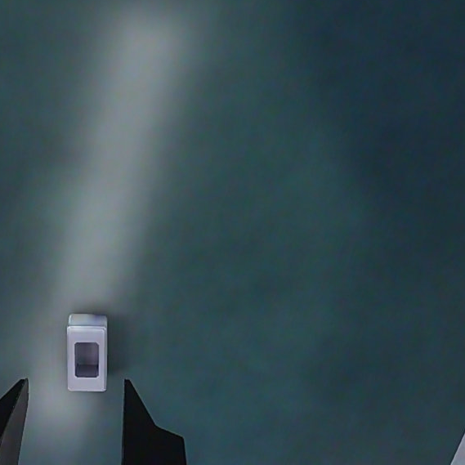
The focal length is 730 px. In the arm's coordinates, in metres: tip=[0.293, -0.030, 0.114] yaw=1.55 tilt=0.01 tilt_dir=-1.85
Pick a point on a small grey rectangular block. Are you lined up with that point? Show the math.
Small grey rectangular block: at (82, 332)
Spot straight below the gripper: (82, 345)
Offset right in the picture ≈ 0.000 m
Offset up in the picture ≈ 0.007 m
Picture right, in the arm's axes = (cos(yaw), sin(yaw)) = (cos(1.55), sin(1.55)) = (0.021, 1.000)
Picture up, in the arm's axes = (-sin(yaw), cos(yaw)) = (-1.000, 0.021)
Move = offset right × picture right + offset up × picture up = 0.000 × (0.021, 1.000) + 0.007 × (-1.000, 0.021) = (-0.007, 0.000) m
New position = tip + move = (0.293, -0.030) + (-0.007, 0.000) = (0.286, -0.030) m
Length of the move = √((-0.007)² + 0.000²) = 0.007 m
Lined up (within 0.02 m)? 0.007 < 0.02, so yes
